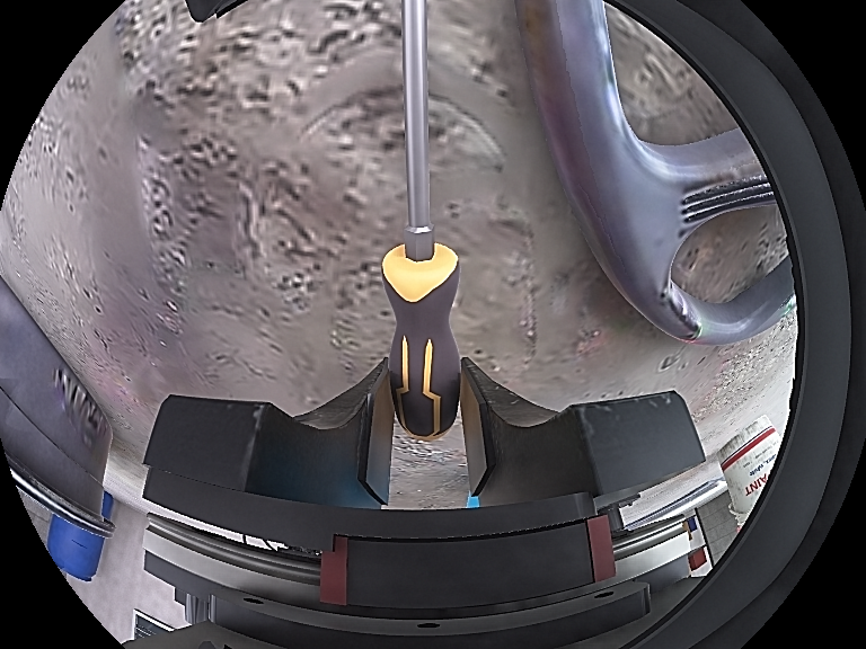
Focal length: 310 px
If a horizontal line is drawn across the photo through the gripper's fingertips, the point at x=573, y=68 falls above it.
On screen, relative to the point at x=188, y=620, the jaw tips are higher.
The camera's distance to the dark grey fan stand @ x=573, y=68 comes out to 72 millimeters.
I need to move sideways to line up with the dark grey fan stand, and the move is 53 millimeters right.
